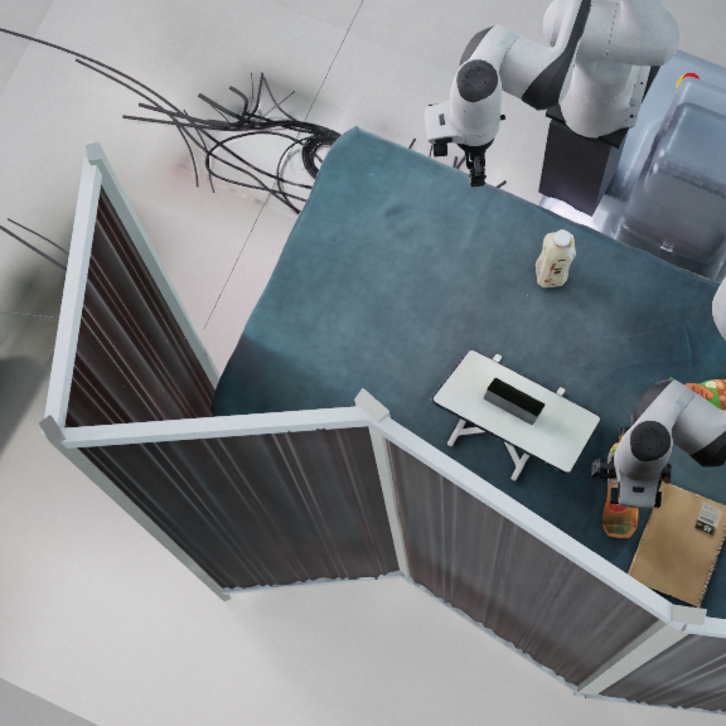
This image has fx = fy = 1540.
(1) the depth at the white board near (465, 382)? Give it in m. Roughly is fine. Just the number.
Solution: 3.0
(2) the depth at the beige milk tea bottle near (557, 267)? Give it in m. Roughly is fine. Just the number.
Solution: 3.0
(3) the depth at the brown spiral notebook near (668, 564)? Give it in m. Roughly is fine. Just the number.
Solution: 3.0
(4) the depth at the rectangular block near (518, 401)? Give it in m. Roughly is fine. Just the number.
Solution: 2.9
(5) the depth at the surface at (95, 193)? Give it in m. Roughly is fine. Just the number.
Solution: 2.3
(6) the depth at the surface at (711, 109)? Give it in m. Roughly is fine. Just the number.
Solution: 3.3
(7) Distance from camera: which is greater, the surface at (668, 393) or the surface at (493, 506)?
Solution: surface at (668, 393)
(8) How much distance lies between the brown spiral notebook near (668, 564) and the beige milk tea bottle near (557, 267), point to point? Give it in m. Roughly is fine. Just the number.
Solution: 0.6
